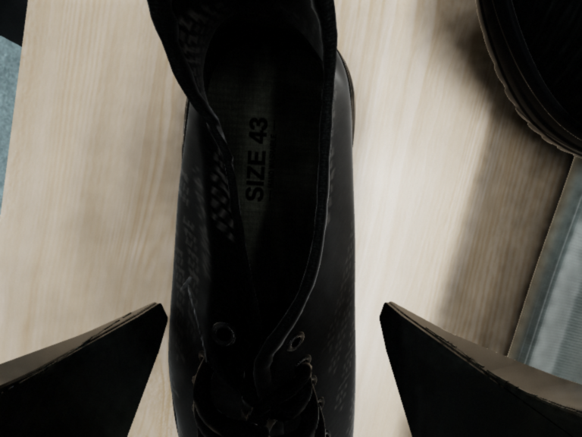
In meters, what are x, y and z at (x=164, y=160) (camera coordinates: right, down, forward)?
(-0.073, -0.034, 0.184)

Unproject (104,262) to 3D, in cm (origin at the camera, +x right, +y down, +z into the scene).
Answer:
(-11.1, 2.6, 19.0)

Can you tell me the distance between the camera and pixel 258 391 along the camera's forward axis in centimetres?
9.6

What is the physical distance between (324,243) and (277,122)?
0.084 metres

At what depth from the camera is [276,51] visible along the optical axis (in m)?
0.153

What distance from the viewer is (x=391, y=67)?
0.590 feet

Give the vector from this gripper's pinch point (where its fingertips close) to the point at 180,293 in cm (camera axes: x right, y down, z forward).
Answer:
(-3.6, -0.2, 0.2)

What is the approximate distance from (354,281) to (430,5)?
0.159 meters

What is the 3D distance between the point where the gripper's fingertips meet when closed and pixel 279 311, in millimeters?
54

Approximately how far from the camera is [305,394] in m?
0.095

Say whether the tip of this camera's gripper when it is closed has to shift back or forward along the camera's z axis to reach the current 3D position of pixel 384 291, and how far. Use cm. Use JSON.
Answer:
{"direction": "forward", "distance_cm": 6.8}

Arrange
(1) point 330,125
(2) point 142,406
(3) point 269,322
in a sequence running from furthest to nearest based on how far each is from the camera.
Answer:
1. (2) point 142,406
2. (3) point 269,322
3. (1) point 330,125

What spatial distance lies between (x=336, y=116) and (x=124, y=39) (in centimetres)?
14.9

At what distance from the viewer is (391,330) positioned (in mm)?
116

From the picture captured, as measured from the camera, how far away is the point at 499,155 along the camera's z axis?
18.4 centimetres

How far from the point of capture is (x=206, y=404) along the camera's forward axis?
0.305ft

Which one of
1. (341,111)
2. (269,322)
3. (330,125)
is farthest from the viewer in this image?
(269,322)

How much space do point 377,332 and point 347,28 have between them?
17.7cm

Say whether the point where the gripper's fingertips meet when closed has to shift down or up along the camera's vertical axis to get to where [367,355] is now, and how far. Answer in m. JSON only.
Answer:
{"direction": "down", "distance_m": 0.052}

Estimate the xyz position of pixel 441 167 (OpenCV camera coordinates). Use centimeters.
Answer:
(8.7, -3.0, 18.5)

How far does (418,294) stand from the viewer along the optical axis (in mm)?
191

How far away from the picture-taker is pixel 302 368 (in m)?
0.099

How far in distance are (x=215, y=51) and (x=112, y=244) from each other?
0.406 ft

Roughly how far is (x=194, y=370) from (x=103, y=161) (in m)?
0.135

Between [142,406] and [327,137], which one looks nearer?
[327,137]

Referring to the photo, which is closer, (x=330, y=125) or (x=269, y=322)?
(x=330, y=125)
